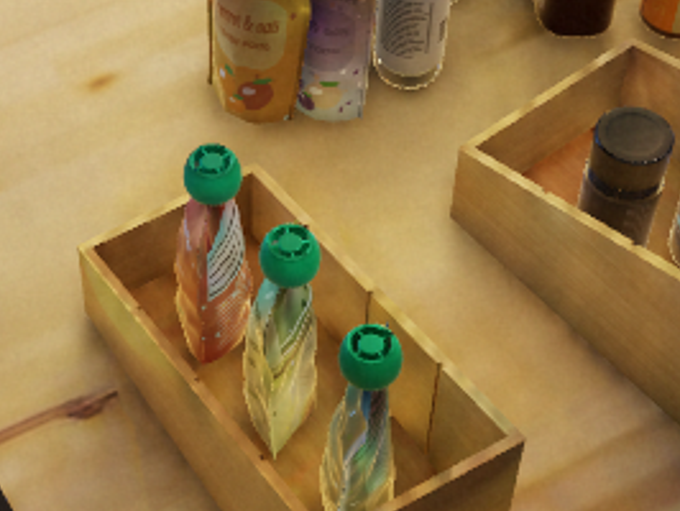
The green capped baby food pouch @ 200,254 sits 99.6 cm from the camera.
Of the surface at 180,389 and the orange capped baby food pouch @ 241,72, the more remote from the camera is the orange capped baby food pouch @ 241,72.
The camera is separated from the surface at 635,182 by 105.6 cm.
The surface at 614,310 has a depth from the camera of 107.8 cm.
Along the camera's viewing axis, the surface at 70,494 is 104.4 cm out.
